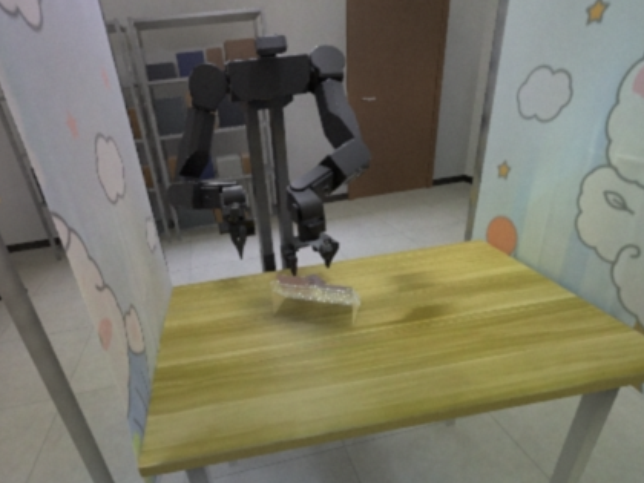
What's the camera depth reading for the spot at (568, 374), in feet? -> 2.3 ft
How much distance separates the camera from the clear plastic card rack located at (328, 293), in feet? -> 2.7 ft
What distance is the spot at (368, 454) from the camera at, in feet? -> 4.4 ft
